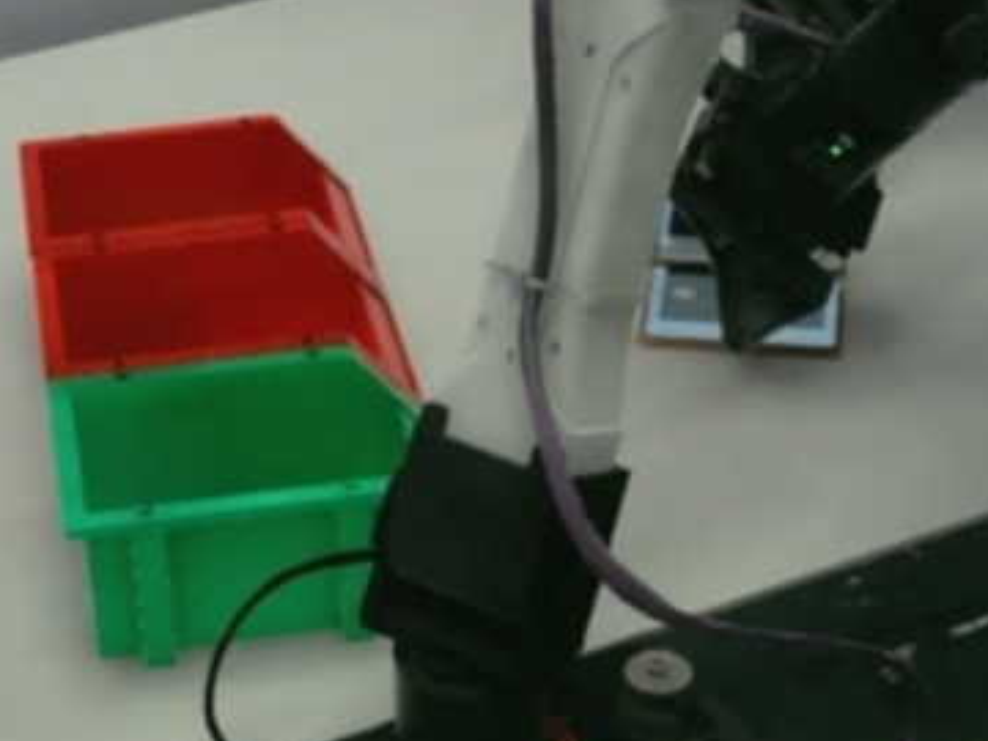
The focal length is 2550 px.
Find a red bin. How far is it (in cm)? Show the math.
Position in the image: (281, 306)
Opposite edges: (36, 289), (394, 317)
Span in the image = sqrt((394 - 36)^2 + (317 - 289)^2) = 359 px
Physical span ≈ 18.2 cm
Depth = focal length * physical span / span in the image = 2550 * 18.2 / 359 = 129.3 cm
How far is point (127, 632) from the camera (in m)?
1.11
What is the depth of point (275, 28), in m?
1.67
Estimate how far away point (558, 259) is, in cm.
95.2
